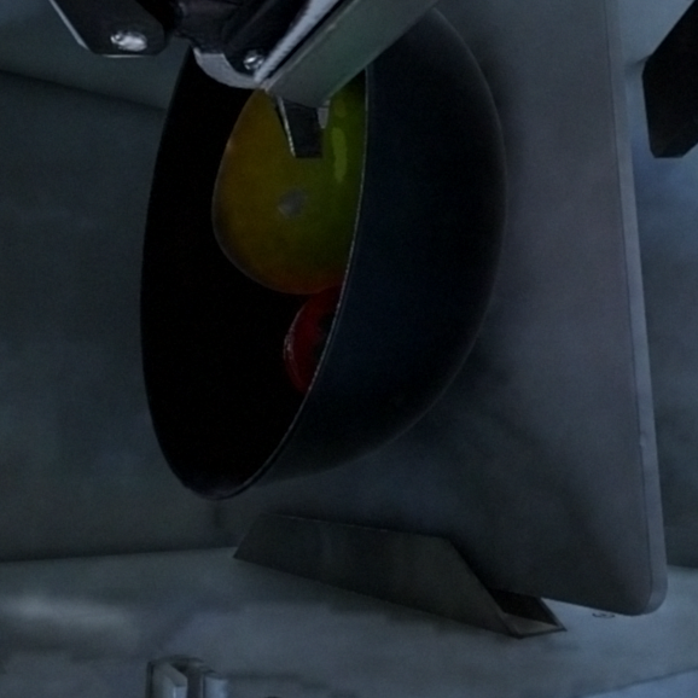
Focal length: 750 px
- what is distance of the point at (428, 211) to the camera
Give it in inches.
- About 6.7 inches from the camera.
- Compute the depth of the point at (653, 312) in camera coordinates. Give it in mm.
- Its depth is about 339 millimetres.
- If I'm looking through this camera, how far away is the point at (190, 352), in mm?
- Looks like 297 millimetres.
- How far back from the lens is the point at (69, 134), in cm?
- The point at (69, 134) sits about 38.4 centimetres away.
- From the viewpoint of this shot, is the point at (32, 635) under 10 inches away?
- Yes
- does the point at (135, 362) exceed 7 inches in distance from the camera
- Yes
